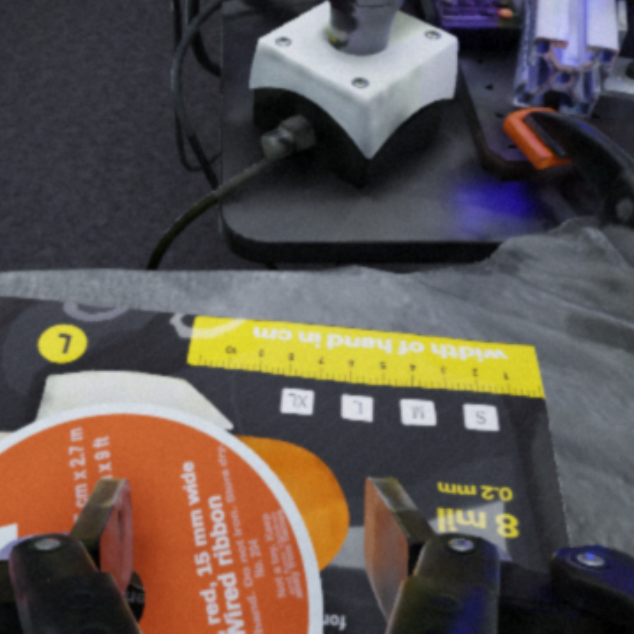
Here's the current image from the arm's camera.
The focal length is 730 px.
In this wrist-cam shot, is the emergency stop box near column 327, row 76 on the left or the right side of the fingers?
The emergency stop box near column 327, row 76? right.
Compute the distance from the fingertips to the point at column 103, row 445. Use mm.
About 42 millimeters from the point at column 103, row 445.
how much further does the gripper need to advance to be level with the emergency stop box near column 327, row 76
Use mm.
186 millimeters ahead.
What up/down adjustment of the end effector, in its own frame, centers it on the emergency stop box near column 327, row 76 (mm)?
Jog 142 millimeters up.
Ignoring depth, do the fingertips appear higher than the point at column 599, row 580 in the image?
Yes.
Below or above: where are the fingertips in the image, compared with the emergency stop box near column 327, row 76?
In the image, the fingertips are below the emergency stop box near column 327, row 76.
